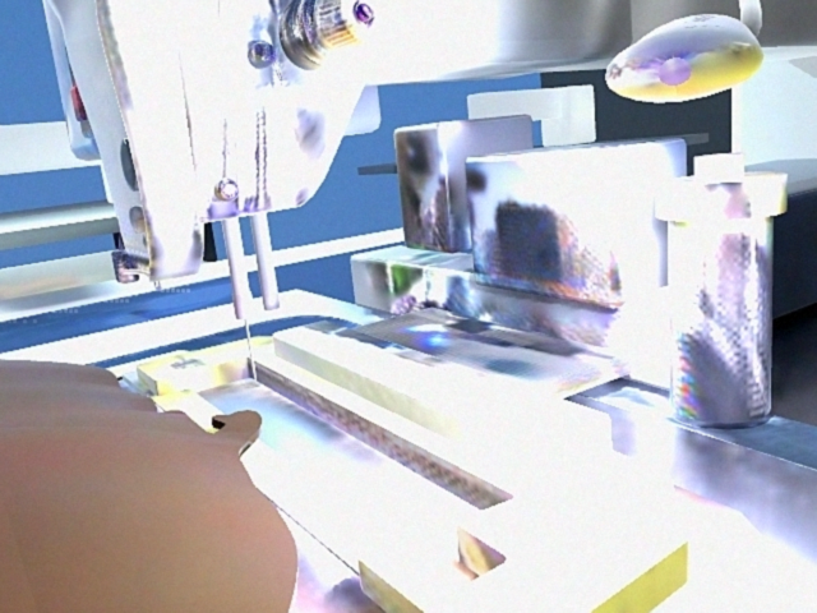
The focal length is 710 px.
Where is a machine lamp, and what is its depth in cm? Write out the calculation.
Pixel: (709, 40)
Endpoints: (607, 82), (756, 38)
Apparent span = √((756 - 607)² + (82 - 38)²) = 155 px
Real span ≈ 2.3 cm
Depth = focal length × real span / apparent span = 710 × 2.3 / 155 = 10.5 cm
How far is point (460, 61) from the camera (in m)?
0.290
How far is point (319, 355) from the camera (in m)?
0.314
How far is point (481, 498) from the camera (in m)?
0.211
